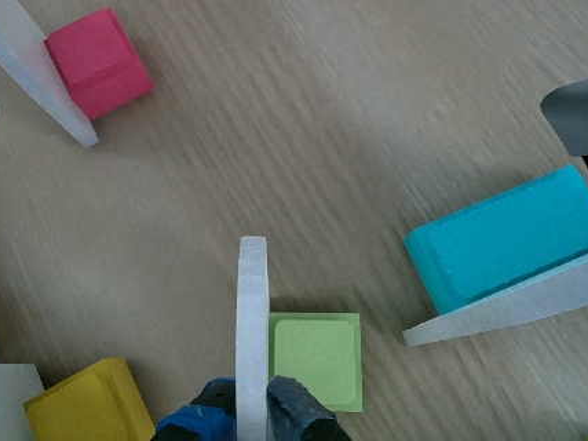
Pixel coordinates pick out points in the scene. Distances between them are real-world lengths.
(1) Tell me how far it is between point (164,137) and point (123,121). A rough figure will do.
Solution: 2 cm.
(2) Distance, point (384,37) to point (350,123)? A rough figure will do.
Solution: 4 cm.
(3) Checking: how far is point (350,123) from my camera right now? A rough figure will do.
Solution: 21 cm.
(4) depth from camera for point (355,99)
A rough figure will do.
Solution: 21 cm.
